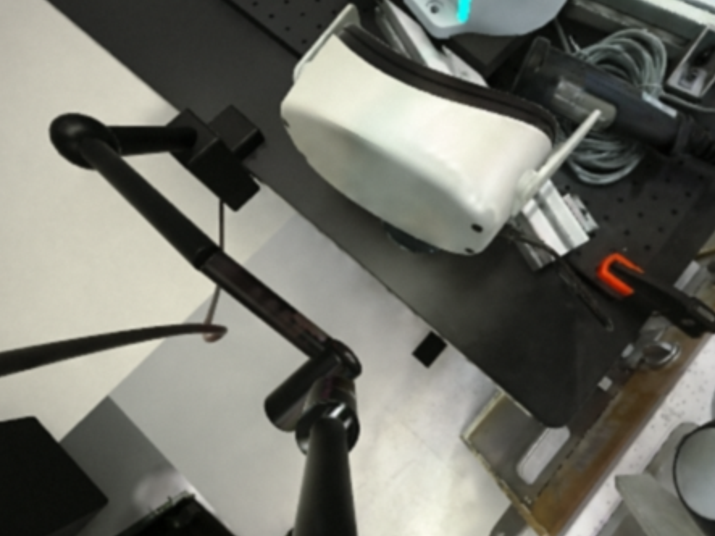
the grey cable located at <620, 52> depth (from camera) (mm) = 325
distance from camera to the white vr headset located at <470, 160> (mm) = 175
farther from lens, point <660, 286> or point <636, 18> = point <636, 18>
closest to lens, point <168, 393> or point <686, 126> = point <686, 126>
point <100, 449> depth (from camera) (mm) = 1004
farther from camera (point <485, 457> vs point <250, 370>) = point <250, 370>
